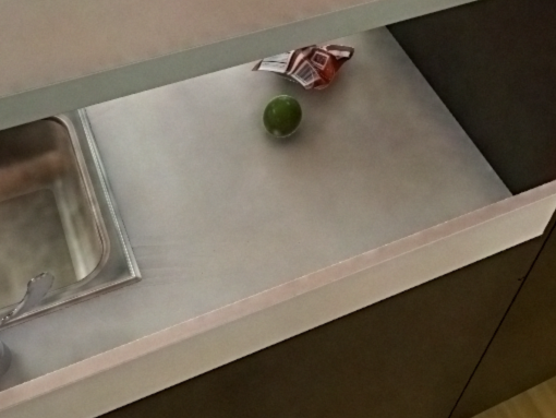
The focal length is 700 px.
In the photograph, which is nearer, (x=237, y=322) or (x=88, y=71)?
(x=88, y=71)

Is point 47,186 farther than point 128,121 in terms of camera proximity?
Yes

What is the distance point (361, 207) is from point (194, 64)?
560mm

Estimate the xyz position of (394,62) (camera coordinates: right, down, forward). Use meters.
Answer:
(0.194, -0.244, 1.143)

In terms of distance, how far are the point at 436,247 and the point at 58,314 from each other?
1.527 ft

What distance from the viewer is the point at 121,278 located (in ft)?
3.009

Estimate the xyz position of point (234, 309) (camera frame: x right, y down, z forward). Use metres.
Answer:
(-0.045, 0.107, 0.780)

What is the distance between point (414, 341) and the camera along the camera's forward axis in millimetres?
1076

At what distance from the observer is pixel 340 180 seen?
1005mm

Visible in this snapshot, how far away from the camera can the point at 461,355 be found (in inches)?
48.91

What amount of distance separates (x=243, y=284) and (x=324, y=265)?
10.7cm

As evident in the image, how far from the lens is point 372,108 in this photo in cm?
108.4

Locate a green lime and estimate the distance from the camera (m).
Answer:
(282,118), 1.009 m

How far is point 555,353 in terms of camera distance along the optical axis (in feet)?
5.056

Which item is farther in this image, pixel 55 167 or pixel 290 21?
pixel 55 167

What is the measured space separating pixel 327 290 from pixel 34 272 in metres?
0.474

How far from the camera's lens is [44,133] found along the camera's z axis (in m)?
1.105

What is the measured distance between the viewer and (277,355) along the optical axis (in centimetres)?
89.7
